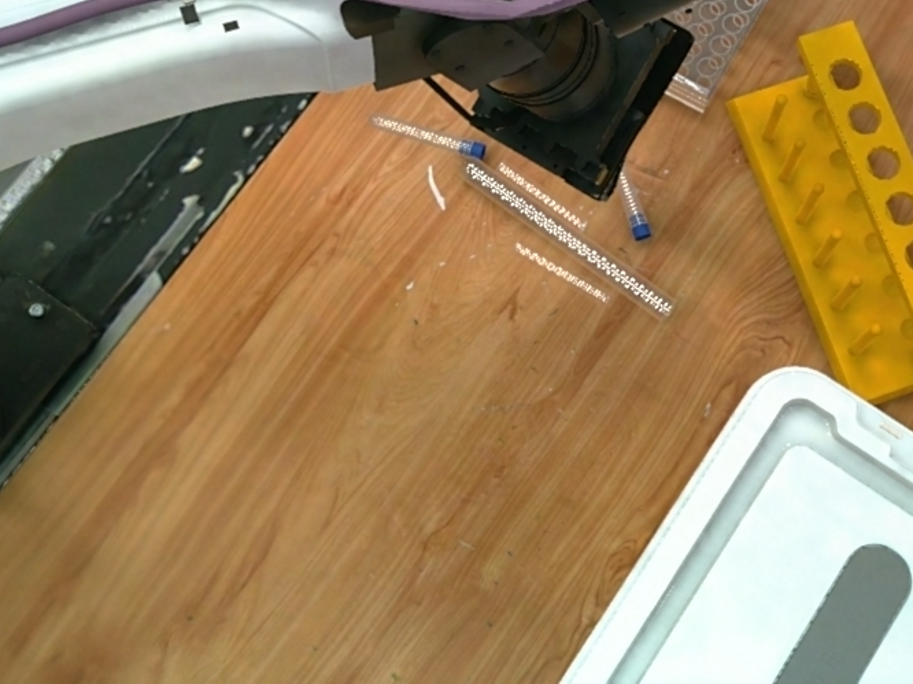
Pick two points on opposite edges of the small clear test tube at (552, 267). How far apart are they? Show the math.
Physical size ~ 7.8 cm
Edge pixels: (514, 245), (612, 302)
Size in pixels = sqrt((612 - 514)**2 + (302 - 245)**2) = 113 px
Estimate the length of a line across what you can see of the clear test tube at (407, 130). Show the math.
Physical size ~ 7.5 cm
Edge pixels: (368, 118), (470, 149)
Size in pixels = sqrt((470 - 368)**2 + (149 - 118)**2) = 107 px
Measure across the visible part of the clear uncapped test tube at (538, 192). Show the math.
Physical size ~ 7.8 cm
Edge pixels: (499, 164), (589, 228)
Size in pixels = sqrt((589 - 499)**2 + (228 - 164)**2) = 110 px
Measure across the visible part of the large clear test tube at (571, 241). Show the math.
Physical size ~ 17.9 cm
Edge pixels: (460, 161), (670, 312)
Size in pixels = sqrt((670 - 460)**2 + (312 - 161)**2) = 259 px
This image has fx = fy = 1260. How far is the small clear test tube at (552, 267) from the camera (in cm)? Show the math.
Depth = focal length * physical size / size in pixels = 1260 * 7.8 / 113 = 87.0 cm
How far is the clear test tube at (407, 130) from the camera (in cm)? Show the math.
Depth = focal length * physical size / size in pixels = 1260 * 7.5 / 107 = 88.3 cm
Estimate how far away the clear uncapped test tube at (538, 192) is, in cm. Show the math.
Depth = focal length * physical size / size in pixels = 1260 * 7.8 / 110 = 89.3 cm
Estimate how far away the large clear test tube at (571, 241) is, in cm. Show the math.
Depth = focal length * physical size / size in pixels = 1260 * 17.9 / 259 = 87.1 cm
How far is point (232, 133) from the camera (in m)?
0.890
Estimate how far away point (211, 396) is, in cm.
84.1
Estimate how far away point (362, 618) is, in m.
0.804
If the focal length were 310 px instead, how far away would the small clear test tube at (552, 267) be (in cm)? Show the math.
Depth = focal length * physical size / size in pixels = 310 * 7.8 / 113 = 21.4 cm
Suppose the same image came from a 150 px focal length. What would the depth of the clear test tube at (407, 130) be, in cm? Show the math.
Depth = focal length * physical size / size in pixels = 150 * 7.5 / 107 = 10.5 cm
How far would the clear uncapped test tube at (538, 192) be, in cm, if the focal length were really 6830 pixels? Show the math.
Depth = focal length * physical size / size in pixels = 6830 * 7.8 / 110 = 484.3 cm
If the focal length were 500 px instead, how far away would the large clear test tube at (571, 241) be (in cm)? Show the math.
Depth = focal length * physical size / size in pixels = 500 * 17.9 / 259 = 34.6 cm
